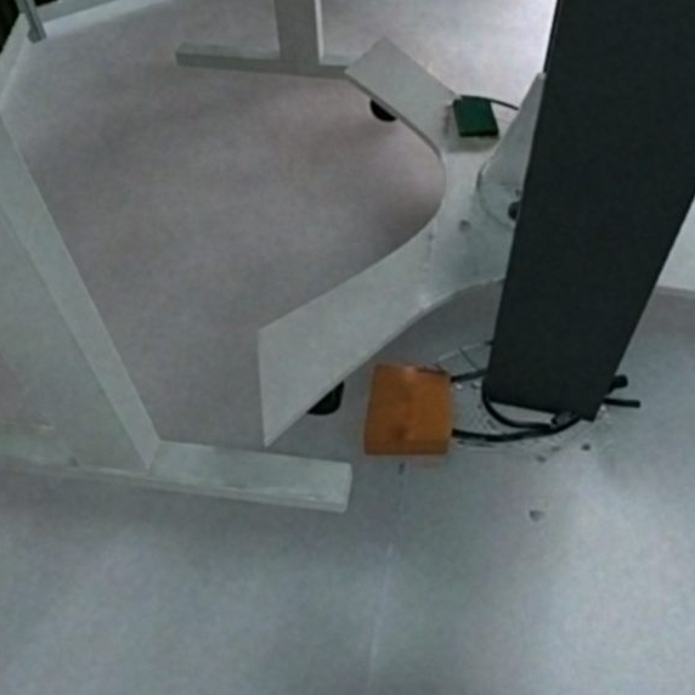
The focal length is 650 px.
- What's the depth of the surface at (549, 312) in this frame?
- approx. 67.1 centimeters
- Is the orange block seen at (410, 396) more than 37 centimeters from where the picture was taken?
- yep
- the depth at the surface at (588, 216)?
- approx. 57.4 centimeters
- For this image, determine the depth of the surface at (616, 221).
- approx. 56.9 centimeters
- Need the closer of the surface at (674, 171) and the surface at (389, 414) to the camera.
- the surface at (674, 171)
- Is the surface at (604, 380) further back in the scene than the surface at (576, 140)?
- yep
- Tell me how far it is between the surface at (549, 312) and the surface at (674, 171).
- approx. 19.3 centimeters
